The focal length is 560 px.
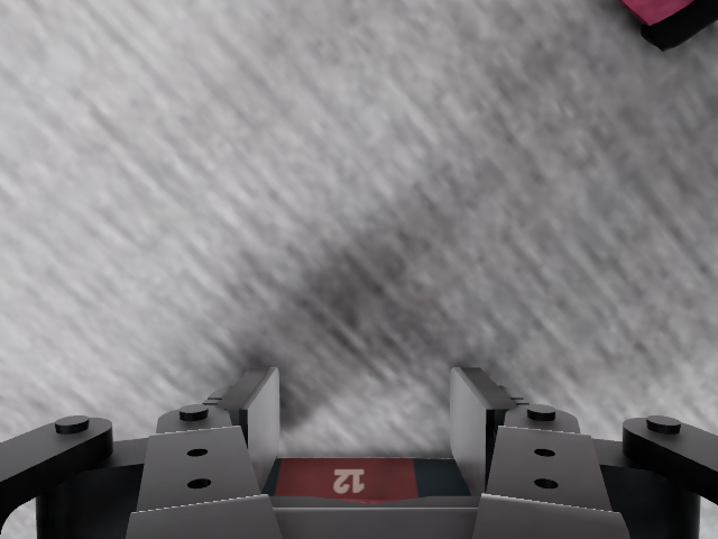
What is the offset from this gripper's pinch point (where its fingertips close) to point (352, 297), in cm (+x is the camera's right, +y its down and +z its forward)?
(-0.3, -2.9, -0.1)

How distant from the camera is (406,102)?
0.12m

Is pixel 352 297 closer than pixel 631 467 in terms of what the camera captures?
No

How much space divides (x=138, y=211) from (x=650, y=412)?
0.456ft

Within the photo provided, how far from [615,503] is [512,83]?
0.08 m

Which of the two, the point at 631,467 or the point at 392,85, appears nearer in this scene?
the point at 631,467

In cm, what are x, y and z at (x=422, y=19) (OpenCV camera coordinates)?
(1.3, -5.2, 11.7)

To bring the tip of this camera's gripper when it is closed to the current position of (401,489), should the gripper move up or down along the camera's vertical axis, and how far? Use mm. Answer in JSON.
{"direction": "down", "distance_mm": 19}

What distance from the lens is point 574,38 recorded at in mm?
118

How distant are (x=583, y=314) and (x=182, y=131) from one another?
10.5cm

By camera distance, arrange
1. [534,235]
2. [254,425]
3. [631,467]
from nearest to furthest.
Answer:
[631,467], [254,425], [534,235]

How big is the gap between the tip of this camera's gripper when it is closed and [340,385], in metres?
0.01

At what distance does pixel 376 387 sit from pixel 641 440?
70 mm

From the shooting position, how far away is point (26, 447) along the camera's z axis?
83 mm

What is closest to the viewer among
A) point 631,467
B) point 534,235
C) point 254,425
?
point 631,467

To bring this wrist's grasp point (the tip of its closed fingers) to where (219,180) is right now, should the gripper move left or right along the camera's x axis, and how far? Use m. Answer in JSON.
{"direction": "left", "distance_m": 0.034}

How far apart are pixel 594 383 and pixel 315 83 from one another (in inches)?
4.01

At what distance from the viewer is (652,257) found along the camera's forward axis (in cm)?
13.3

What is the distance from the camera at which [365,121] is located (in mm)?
124

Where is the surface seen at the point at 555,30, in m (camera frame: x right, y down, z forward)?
(0.042, -0.050, 0.118)

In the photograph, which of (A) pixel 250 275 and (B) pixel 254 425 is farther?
(A) pixel 250 275

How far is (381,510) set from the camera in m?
0.07

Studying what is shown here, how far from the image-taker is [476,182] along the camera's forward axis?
128 mm

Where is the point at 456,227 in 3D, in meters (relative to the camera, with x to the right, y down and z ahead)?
(0.023, -0.010, 0.131)

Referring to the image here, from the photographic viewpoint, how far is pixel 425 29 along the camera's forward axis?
118 millimetres

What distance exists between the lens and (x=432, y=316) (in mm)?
138
